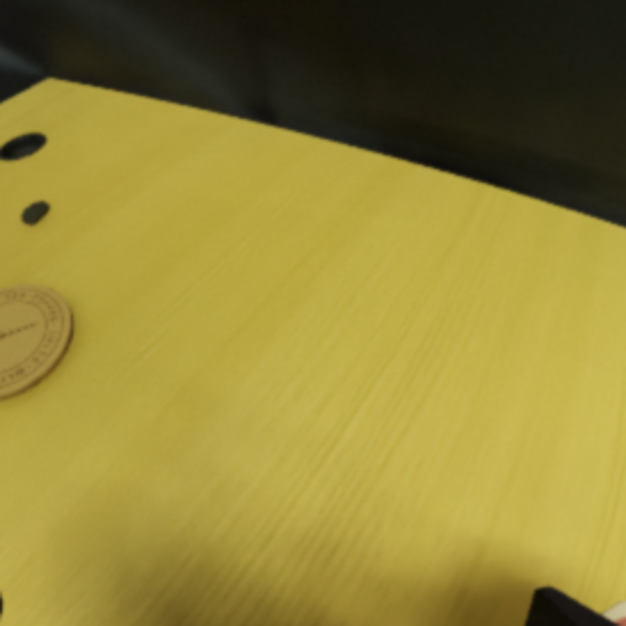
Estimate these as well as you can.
The round coaster located at x=23, y=343 lies at roughly 30.7 cm from the camera.
The point at x=108, y=119 lies at roughly 53.0 cm from the camera.
The point at x=227, y=113 lies at roughly 52.9 cm from the camera.
The point at x=325, y=10 lies at roughly 34.3 cm from the camera.
The point at x=565, y=549 lies at roughly 22.0 cm from the camera.
The point at x=403, y=135 lies at roughly 43.5 cm from the camera.
From where the picture was taken, the point at x=355, y=350 is about 31.0 cm away.
The point at x=522, y=268 has a depth from the camera of 35.5 cm.
